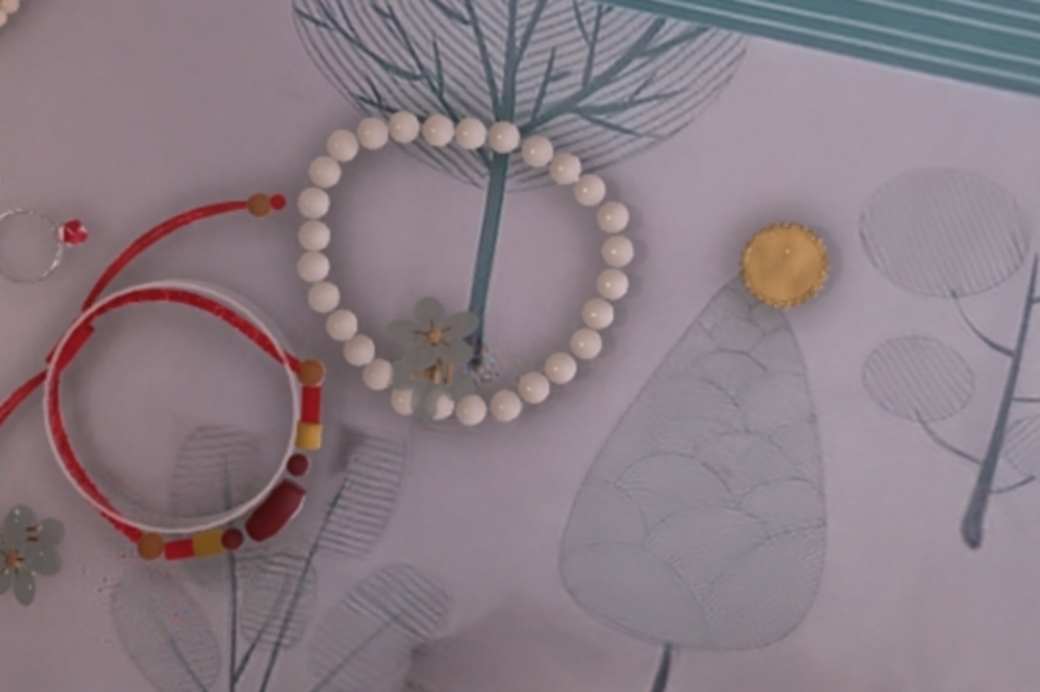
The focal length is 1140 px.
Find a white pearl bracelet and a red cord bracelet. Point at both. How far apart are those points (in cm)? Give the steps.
White pearl bracelet: pixel (373, 134), depth ≈ 25.7 cm
Red cord bracelet: pixel (270, 510), depth ≈ 25.8 cm
Difference across the image ≈ 8.9 cm
Depth difference = 25.8 - 25.7 = 0.1 cm
Straight-line distance = √(difference across the image² + depth difference²) = √(8.9² + 0.1²) = 8.9 cm
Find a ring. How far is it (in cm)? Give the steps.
Location: (68, 237)
Edge pixels: (6, 211), (58, 266)
Size in the image = √((58 - 6)² + (266 - 211)²) = 76 px
Actual size ≈ 1.7 cm
Depth = focal length × actual size / size in the image = 1140 × 1.7 / 76 = 25.5 cm
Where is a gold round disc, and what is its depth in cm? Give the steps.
Location: (786, 270)
Edge pixels: (739, 264), (828, 264)
Size in the image = 828 - 739 = 89 px
Actual size ≈ 2.0 cm
Depth = focal length × actual size / size in the image = 1140 × 2.0 / 89 = 25.6 cm
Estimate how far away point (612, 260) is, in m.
0.259
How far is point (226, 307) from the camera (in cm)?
26.0
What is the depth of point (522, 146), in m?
0.259
